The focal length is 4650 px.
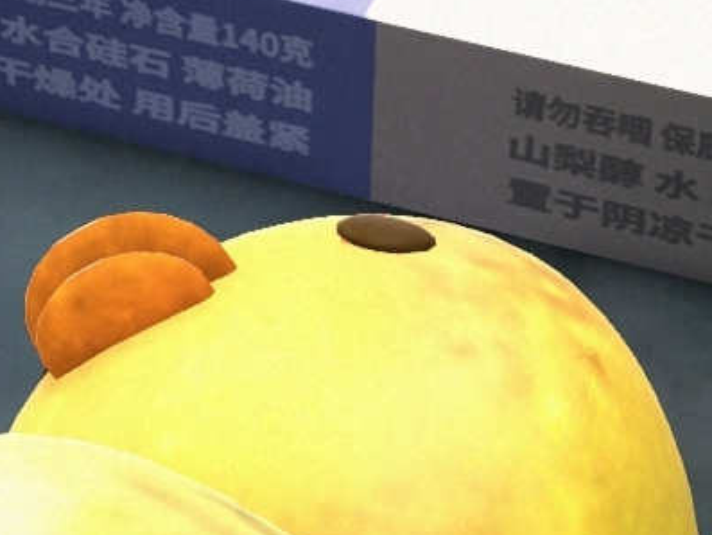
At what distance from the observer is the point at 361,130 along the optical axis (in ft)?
2.24

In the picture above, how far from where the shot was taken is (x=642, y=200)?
67.3 cm

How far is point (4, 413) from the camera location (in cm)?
65.4

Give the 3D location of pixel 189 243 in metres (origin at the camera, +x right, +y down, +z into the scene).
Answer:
(-0.020, -0.003, 0.551)

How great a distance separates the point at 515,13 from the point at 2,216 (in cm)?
8.3

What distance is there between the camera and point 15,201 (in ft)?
2.27

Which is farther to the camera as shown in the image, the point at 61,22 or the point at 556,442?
the point at 61,22

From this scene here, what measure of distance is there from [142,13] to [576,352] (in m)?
0.15

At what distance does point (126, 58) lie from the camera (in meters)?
0.69

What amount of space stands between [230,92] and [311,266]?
141 millimetres

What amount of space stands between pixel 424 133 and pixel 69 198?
55 mm

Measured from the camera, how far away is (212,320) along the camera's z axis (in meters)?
0.55

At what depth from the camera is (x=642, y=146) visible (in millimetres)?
667

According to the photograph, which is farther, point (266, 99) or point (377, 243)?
point (266, 99)

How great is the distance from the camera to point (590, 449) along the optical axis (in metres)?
0.55

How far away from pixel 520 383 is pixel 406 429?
0.058ft

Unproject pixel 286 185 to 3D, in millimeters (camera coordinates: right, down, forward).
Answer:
(-10, -12, 697)

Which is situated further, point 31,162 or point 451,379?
point 31,162

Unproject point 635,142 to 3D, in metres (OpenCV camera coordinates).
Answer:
(0.040, -0.018, 0.667)

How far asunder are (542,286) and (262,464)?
0.05 meters

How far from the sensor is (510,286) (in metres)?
0.56
